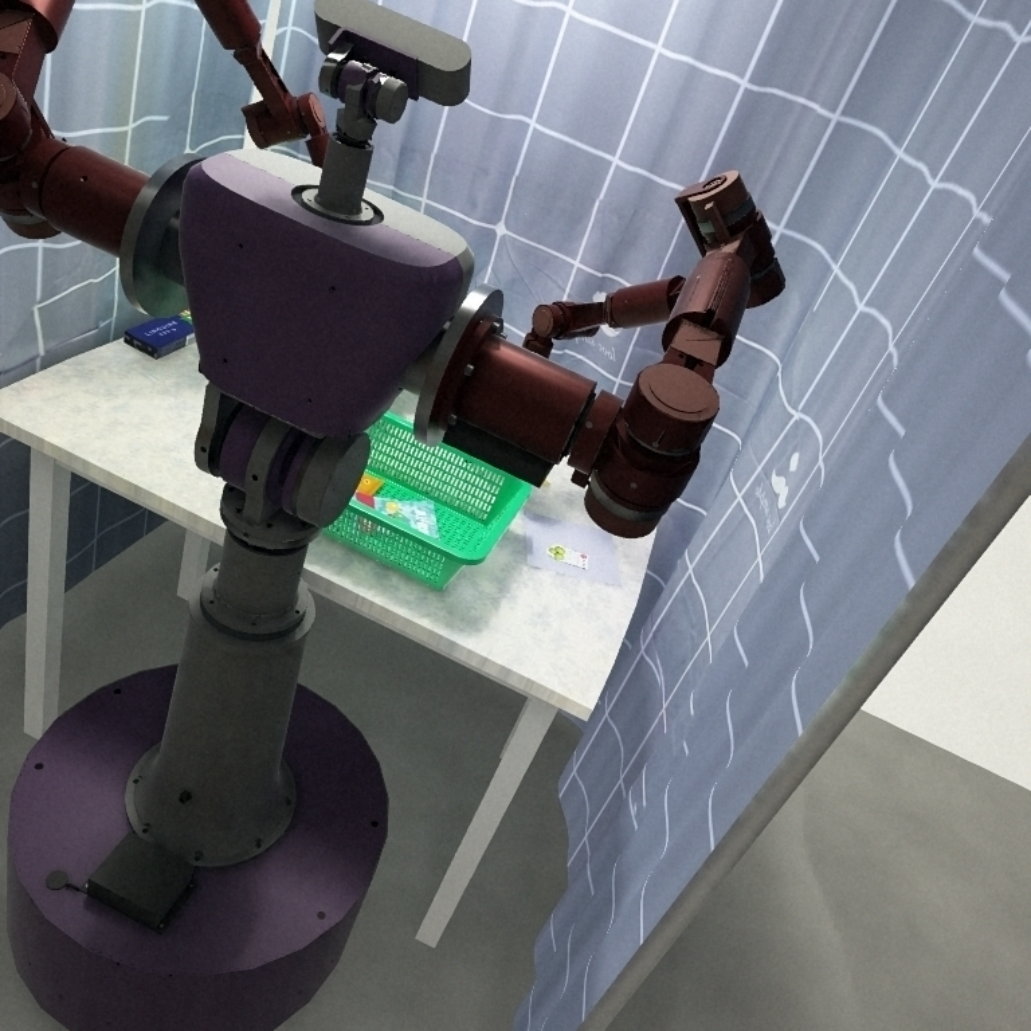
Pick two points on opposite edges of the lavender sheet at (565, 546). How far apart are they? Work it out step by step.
True size ≈ 15.7 cm
Opposite edges: (526, 537), (615, 559)
Size in the image = √((615 − 526)² + (559 − 537)²) = 92 px
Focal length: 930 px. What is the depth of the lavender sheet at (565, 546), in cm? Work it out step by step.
Distance from the camera = focal length × true size / size in the image = 930 × 15.7 / 92 = 158.7 cm
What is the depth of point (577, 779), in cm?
180.7
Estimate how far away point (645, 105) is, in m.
1.44
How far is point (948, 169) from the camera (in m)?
1.13
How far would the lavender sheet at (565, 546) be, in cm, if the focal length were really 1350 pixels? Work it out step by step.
Distance from the camera = focal length × true size / size in the image = 1350 × 15.7 / 92 = 230.4 cm
